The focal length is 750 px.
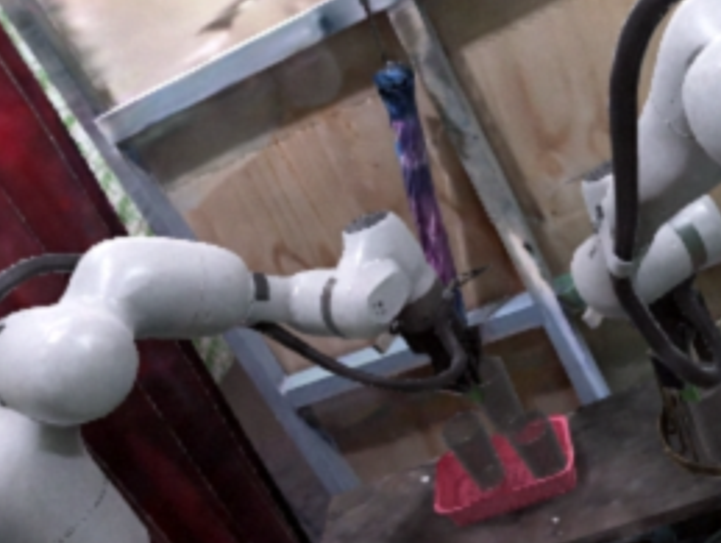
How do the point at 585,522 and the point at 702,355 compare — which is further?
the point at 585,522

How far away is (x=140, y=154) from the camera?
56.01 inches

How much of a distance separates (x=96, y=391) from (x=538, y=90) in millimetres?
838

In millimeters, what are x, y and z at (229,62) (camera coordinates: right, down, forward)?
(-213, -346, 1232)

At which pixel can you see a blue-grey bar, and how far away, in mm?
[516, 318], 1382 mm

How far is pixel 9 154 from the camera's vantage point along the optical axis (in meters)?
1.19

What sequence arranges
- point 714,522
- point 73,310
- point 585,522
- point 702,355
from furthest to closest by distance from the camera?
point 714,522 → point 585,522 → point 702,355 → point 73,310

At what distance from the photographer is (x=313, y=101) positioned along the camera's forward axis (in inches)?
51.28

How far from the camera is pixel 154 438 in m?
1.27

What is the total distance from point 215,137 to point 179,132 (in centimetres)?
6.8

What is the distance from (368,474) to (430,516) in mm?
427

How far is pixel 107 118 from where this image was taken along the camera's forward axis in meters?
1.33

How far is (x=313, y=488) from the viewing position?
2.43m

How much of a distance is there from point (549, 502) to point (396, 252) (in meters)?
0.49

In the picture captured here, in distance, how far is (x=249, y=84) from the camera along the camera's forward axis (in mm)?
1309

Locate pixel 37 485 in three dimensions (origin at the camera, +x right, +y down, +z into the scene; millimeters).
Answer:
(-288, 189, 732)

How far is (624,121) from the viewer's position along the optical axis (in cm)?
58.4

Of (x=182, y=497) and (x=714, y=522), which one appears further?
(x=714, y=522)
